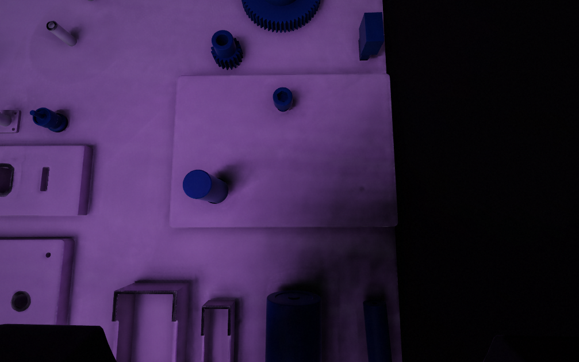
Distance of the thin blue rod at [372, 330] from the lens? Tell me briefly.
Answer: Around 0.173 m.
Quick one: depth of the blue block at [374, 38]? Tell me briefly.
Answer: 0.184 m or so.
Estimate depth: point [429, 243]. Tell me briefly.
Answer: Its depth is about 0.198 m.
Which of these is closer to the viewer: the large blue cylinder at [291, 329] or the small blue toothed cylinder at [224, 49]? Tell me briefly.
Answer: The large blue cylinder, I think.
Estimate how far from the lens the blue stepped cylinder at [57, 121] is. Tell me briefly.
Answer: I'd estimate 0.197 m.
